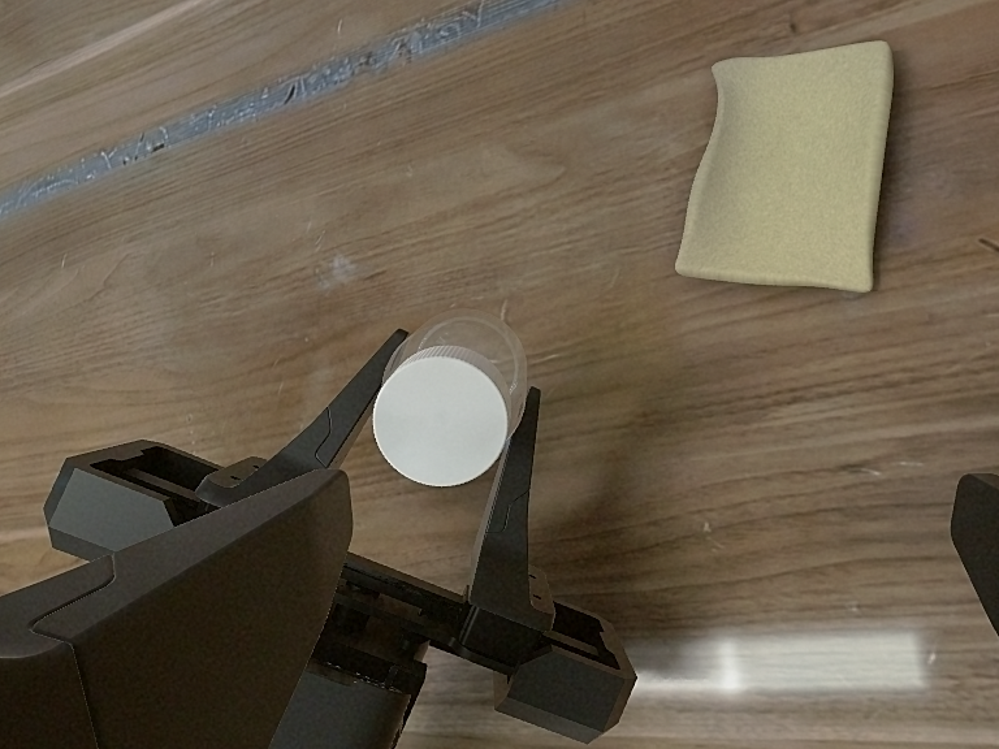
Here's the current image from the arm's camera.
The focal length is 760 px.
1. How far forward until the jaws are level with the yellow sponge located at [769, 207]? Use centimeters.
approx. 22.7cm
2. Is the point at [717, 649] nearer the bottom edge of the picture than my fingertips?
yes
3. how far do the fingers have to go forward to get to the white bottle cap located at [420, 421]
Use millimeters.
approx. 96mm
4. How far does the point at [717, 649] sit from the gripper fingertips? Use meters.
approx. 0.216m
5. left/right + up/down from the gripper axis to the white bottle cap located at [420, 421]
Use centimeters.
5.5cm left; 2.5cm down
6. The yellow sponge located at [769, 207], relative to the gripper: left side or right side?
right
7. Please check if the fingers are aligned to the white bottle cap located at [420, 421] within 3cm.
no
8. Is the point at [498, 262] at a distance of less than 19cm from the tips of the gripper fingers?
no
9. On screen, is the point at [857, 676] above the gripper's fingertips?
no
